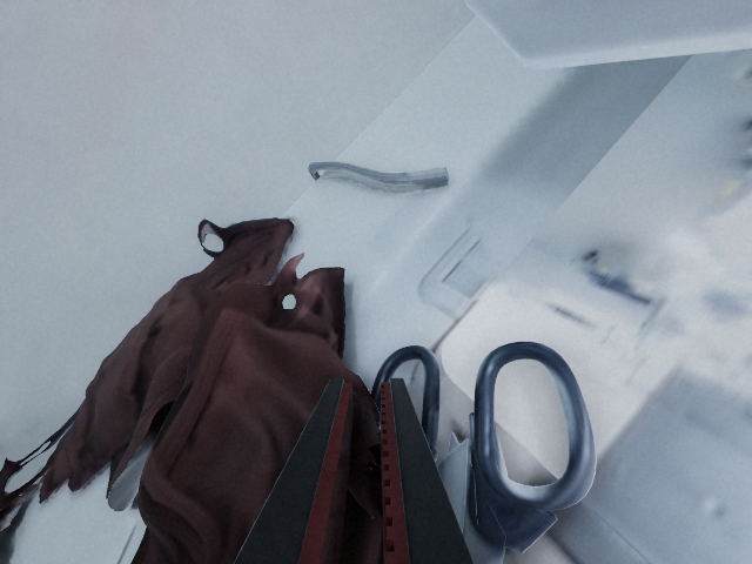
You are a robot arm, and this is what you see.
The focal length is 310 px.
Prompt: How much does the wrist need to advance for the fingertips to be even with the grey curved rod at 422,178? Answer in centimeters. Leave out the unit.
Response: 9.5

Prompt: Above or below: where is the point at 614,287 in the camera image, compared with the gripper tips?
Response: above

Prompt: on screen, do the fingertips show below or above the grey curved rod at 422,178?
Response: below

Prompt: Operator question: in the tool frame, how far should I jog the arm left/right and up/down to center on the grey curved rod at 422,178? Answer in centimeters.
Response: right by 3.1 and up by 9.8

